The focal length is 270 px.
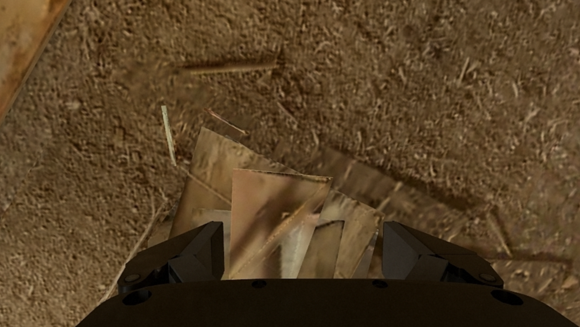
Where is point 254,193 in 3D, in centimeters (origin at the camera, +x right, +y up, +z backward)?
(-2.4, -2.0, -18.2)

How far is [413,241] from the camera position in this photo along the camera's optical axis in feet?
0.35

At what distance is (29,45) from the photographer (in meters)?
0.17

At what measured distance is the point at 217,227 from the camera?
0.405 ft

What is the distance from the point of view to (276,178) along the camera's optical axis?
18.0cm

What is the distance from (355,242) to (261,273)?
71mm

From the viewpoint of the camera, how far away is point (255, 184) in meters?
0.18

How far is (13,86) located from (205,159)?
13.2cm

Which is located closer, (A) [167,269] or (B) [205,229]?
(A) [167,269]

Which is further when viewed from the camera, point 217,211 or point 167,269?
point 217,211

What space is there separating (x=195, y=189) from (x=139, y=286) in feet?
0.36

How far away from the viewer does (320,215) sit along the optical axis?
0.19 meters

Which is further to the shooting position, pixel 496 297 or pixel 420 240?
pixel 420 240

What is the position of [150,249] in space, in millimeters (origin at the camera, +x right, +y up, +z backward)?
(-53, -32, -101)

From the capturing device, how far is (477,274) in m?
0.08

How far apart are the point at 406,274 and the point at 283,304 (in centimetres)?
7.8

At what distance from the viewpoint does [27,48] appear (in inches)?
6.76
